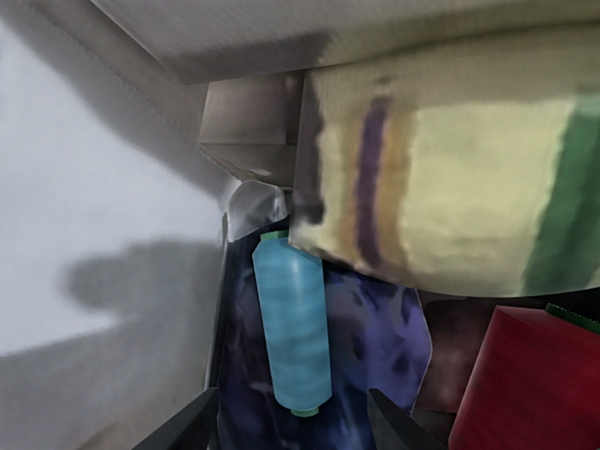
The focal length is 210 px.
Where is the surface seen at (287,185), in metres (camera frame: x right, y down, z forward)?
(-0.015, -0.045, 0.240)

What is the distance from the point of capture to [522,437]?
9.7cm

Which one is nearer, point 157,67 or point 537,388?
point 537,388

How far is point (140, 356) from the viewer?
13.9 cm

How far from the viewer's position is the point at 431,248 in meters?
0.09

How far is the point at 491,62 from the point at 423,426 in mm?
226

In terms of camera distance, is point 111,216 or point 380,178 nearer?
point 380,178

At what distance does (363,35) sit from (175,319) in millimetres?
208

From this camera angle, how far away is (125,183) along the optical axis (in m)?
0.12

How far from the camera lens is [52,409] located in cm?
10.1

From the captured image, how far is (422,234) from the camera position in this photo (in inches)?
3.60

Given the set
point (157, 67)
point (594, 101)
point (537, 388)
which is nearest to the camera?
point (594, 101)

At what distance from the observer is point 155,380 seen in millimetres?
152

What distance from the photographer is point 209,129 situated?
0.15m

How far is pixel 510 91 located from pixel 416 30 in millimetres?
40

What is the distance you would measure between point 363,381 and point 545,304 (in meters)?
0.13

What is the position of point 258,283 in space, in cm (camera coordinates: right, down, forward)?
(-2.8, 4.1, 14.4)

